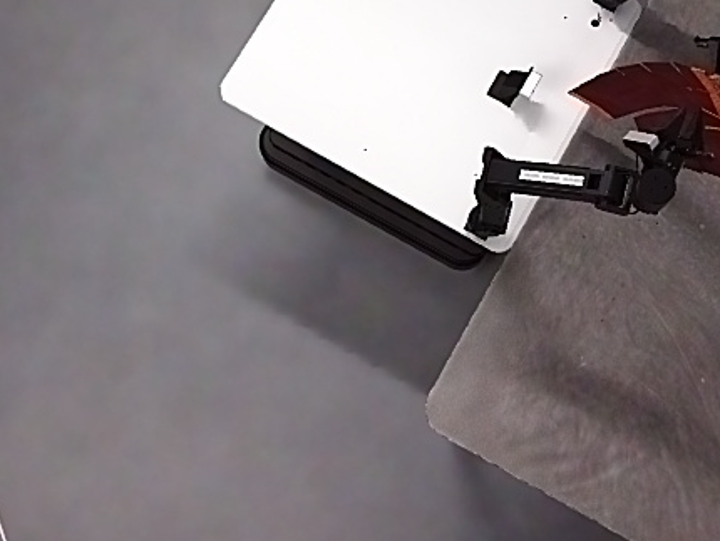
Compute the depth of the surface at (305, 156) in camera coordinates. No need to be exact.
Around 3.3 m
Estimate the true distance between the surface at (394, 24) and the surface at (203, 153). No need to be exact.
Around 0.9 m
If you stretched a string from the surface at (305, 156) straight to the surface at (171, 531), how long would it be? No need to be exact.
Around 1.0 m
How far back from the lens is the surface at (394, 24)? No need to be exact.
Around 2.7 m
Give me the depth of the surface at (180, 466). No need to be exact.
Around 3.3 m
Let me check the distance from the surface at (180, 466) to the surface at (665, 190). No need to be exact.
Around 1.8 m
